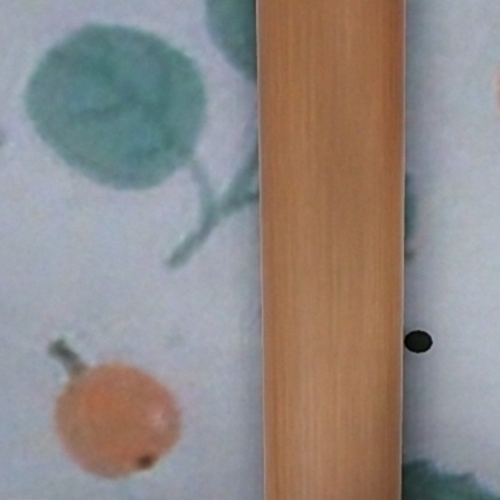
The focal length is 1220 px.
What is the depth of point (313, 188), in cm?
20.3
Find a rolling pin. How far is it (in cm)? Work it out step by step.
Location: (321, 47)
Endpoints: (260, 215), (403, 215)
Span in pixels = 403 - 260 = 143 px
Real span: about 2.5 cm
Distance = focal length * real span / span in pixels = 1220 * 2.5 / 143 = 21.3 cm
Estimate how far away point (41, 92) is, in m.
0.225
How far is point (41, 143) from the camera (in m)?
0.227
